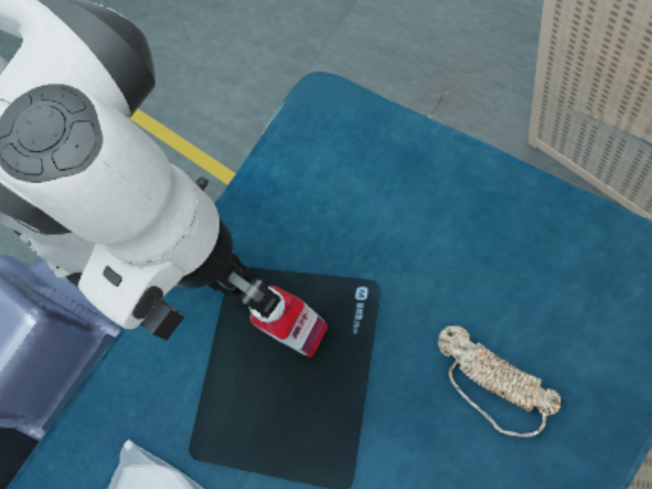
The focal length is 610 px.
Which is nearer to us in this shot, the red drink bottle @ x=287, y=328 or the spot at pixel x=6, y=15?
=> spot at pixel x=6, y=15
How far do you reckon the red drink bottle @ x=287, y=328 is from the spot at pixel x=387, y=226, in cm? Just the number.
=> 26.0
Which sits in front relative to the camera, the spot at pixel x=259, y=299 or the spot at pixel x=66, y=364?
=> spot at pixel x=259, y=299
